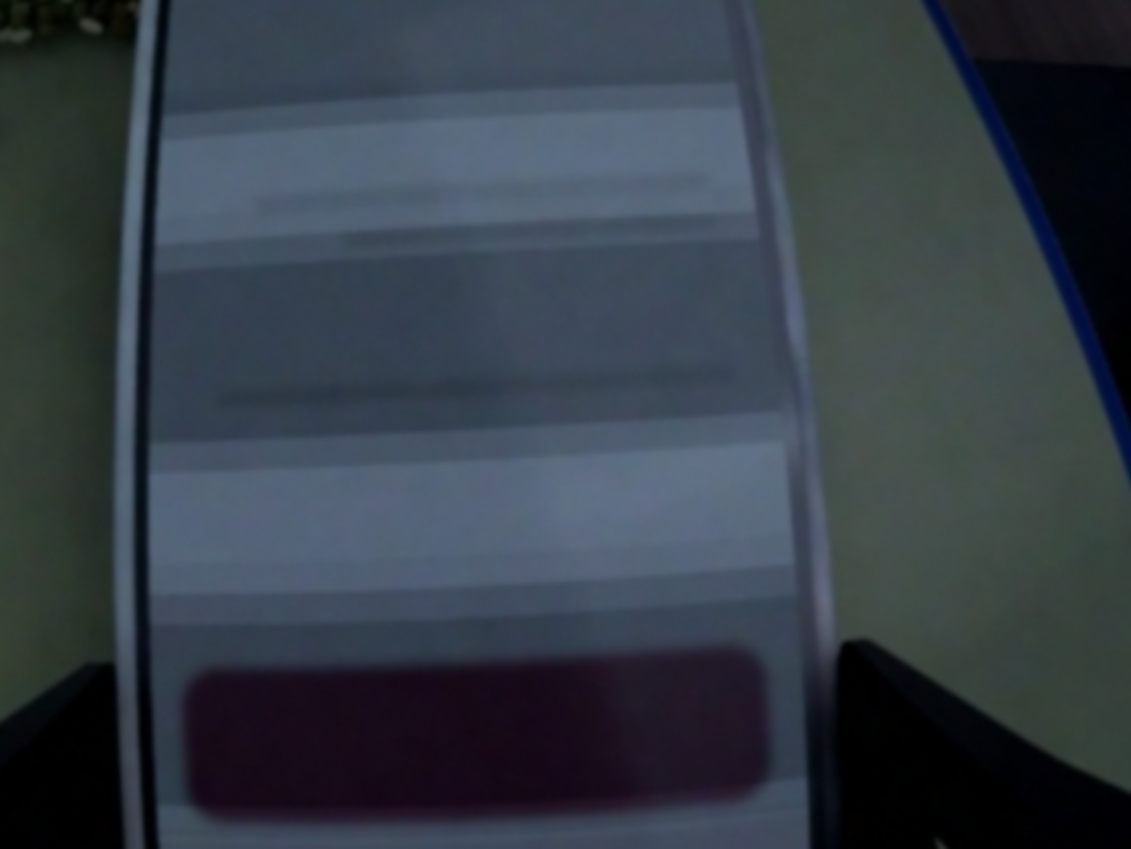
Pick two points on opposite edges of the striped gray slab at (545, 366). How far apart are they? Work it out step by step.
Physical size: about 7.5 cm
Edge pixels: (116, 386), (810, 354)
Apparent size = sqrt((810 - 116)^2 + (386 - 354)^2) = 695 px
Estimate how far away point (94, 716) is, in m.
0.098
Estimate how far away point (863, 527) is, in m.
0.188
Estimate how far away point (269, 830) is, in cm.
10.1
